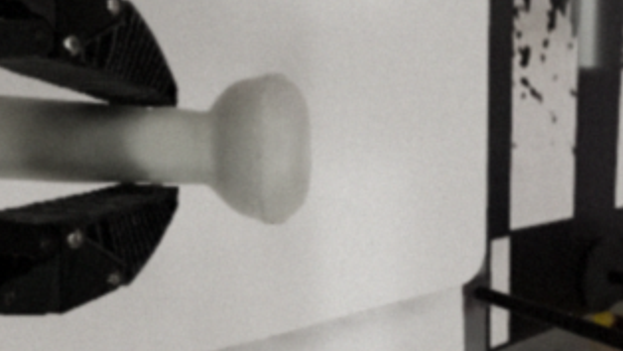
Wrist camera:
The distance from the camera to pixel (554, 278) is 175.8 cm.
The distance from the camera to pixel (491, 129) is 153.1 cm.
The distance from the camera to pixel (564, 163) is 173.9 cm.
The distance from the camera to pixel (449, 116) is 42.9 cm.
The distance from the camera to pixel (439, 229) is 43.1 cm.
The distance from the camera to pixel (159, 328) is 31.5 cm.
